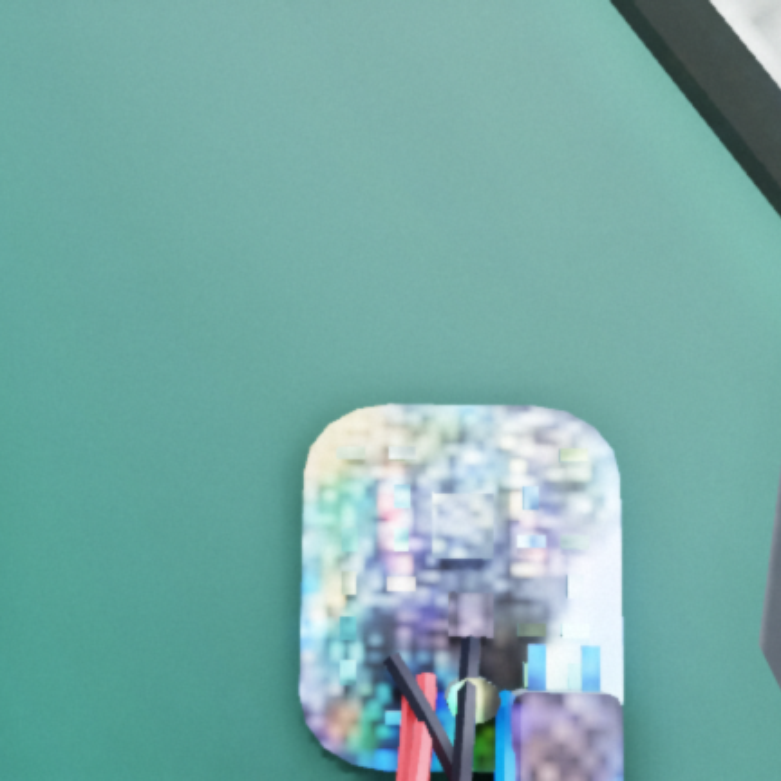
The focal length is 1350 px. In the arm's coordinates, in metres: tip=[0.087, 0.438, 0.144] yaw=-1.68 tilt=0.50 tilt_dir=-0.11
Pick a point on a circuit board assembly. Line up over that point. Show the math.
Circuit board assembly: pixel (429, 635)
Going straight down, the gripper lands at: (375, 526)
Gap right in the image ≈ 0.006 m
Gap up in the image ≈ -0.012 m
Image right, in the arm's axes = (cos(yaw), sin(yaw)) = (cos(-1.68), sin(-1.68)) = (-0.109, -0.994)
Image up, in the arm's axes = (-sin(yaw), cos(yaw)) = (0.994, -0.109)
Move = gap right · image right + gap up · image up = 0.006 · (-0.109, -0.994) + (-0.012) · (0.994, -0.109) = (-0.013, -0.005) m
New position = tip + move = (0.087, 0.438) + (-0.013, -0.005) = (0.074, 0.433) m
Distance to move = √((-0.013)² + (-0.005)²) = 0.014 m
Lined up before moving (within 0.02 m)? 0.014 < 0.02, so yes
